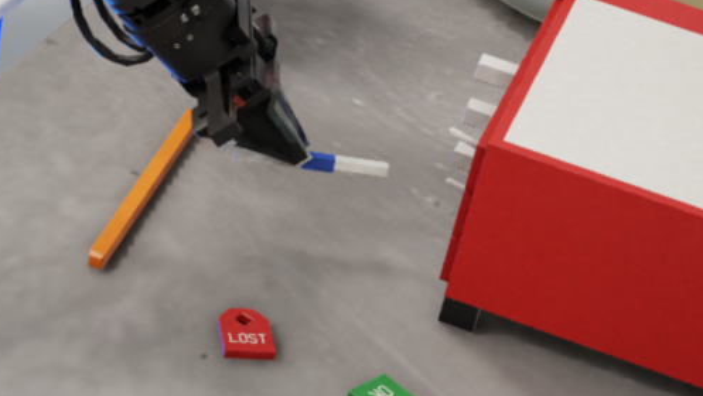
**Q: distance between the bar located at (120, 217) and the red tag located at (248, 337)?**
Approx. 13 cm.

**Can you tell me whether the red tag located at (248, 337) or the spot at (488, 43) is closer to the camera?**
The red tag located at (248, 337).

**What's the depth to the bar located at (120, 217)?**
Approx. 136 cm.

**Estimate depth: the spot at (61, 193).**
Approx. 139 cm.

**Tell me how far into the scene the spot at (279, 290) sits, measured from the camera.**
Approx. 135 cm.

**The spot at (464, 38) is how far from the camera?**
Approx. 165 cm.

**I'd like the distance from the camera to the spot at (12, 253).**
Approx. 132 cm.

